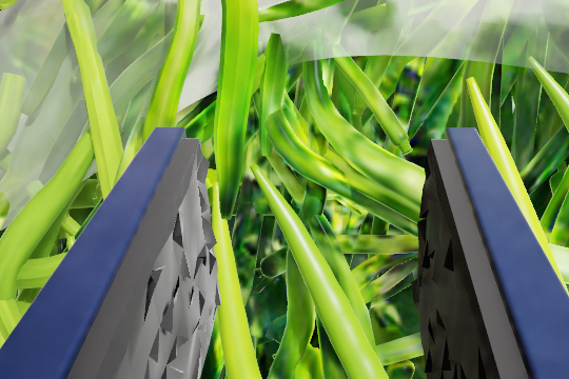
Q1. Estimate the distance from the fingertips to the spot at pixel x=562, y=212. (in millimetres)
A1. Around 144 millimeters, I'd say.

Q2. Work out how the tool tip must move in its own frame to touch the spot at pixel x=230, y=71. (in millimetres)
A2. It's 30 millimeters left, 22 millimeters down and 116 millimeters forward in the gripper's frame.

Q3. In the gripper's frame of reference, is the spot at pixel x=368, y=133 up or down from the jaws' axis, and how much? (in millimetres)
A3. For the arm to point straight at the spot at pixel x=368, y=133, its up/down shift in the gripper's frame is 64 millimeters down.

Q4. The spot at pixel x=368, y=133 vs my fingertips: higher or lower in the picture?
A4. The spot at pixel x=368, y=133 is higher in the picture.

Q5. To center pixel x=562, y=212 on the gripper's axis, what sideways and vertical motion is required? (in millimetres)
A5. The sideways and vertical offset from the gripper's axis to pixel x=562, y=212 is 76 millimeters right and 65 millimeters down.

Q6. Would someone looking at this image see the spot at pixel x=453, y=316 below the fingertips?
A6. Yes.

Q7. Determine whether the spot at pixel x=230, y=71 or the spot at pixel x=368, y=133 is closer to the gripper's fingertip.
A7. I'd say the spot at pixel x=230, y=71.

